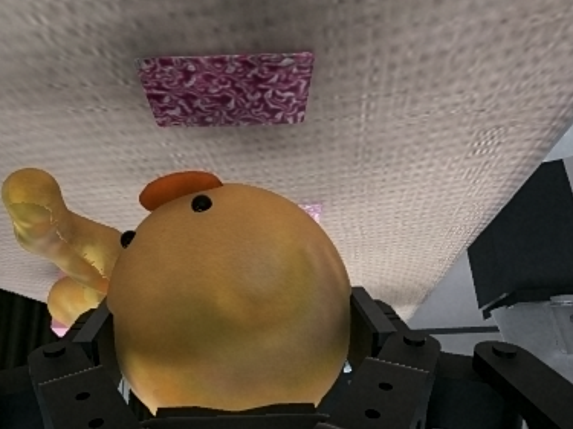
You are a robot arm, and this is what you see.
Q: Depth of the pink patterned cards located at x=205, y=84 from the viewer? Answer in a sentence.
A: The range from the camera to the pink patterned cards located at x=205, y=84 is 231 mm.
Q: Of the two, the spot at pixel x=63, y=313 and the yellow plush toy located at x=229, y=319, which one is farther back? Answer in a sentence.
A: Of the spot at pixel x=63, y=313 and the yellow plush toy located at x=229, y=319, the one with the larger depth is the spot at pixel x=63, y=313.
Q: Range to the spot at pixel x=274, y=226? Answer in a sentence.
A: From the lens, the spot at pixel x=274, y=226 is about 125 mm away.
